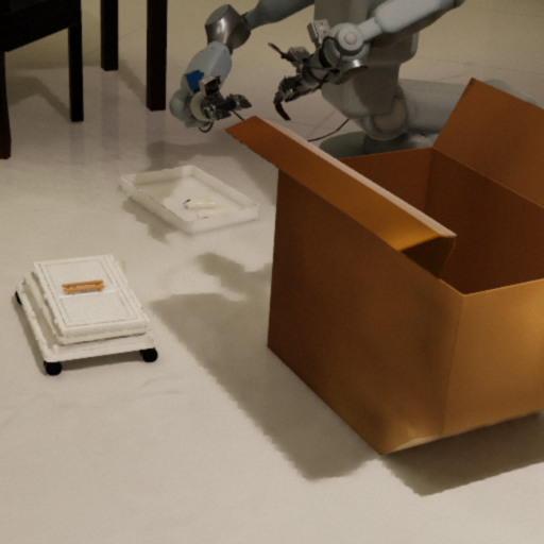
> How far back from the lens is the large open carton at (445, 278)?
2.80 m
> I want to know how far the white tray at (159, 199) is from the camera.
3.57 m
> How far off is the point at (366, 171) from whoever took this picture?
2.70 m
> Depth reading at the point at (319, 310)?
2.52 m
